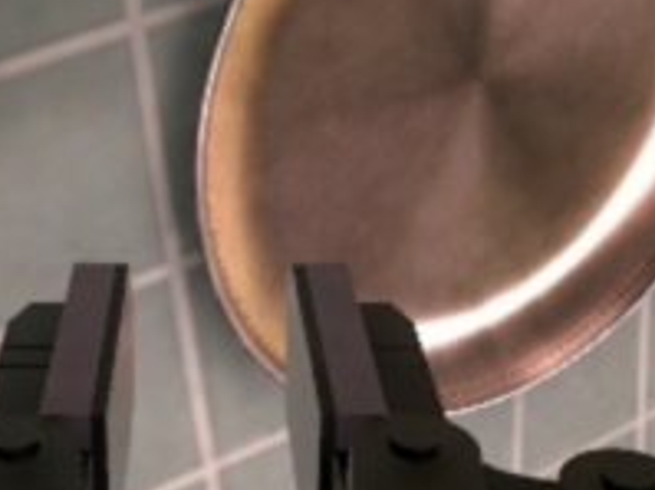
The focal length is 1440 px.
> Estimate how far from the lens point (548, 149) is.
Its depth is about 11.7 inches.
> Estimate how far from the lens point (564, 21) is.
Its depth is about 11.2 inches.
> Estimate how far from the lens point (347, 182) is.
Its depth is about 10.7 inches.
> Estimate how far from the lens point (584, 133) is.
Its depth is about 11.9 inches.
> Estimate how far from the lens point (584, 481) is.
Its depth is about 5.2 inches.
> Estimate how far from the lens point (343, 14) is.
Its depth is about 10.0 inches.
